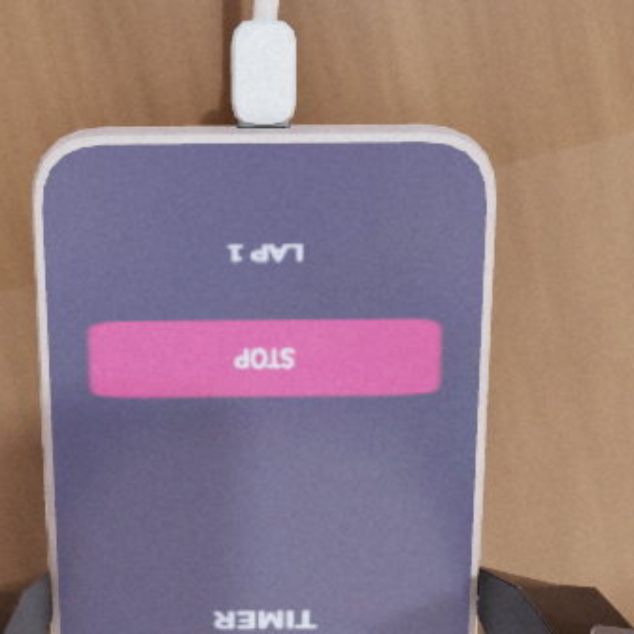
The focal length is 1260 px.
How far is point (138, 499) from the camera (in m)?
0.217
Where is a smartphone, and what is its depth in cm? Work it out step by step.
Location: (265, 340)
Edge pixels: (39, 379), (488, 379)
Span in pixels = 488 - 39 = 449 px
True span ≈ 7.5 cm
Depth = focal length · true span / span in pixels = 1260 · 7.5 / 449 = 21.0 cm
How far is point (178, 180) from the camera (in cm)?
20.3
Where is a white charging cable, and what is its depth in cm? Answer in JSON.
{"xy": [268, 10], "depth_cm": 20.2}
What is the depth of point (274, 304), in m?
0.208
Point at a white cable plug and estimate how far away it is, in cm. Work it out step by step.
Location: (274, 89)
Edge pixels: (264, 18), (264, 126)
Span in pixels = 126 - 18 = 108 px
True span ≈ 1.7 cm
Depth = focal length · true span / span in pixels = 1260 · 1.7 / 108 = 19.8 cm
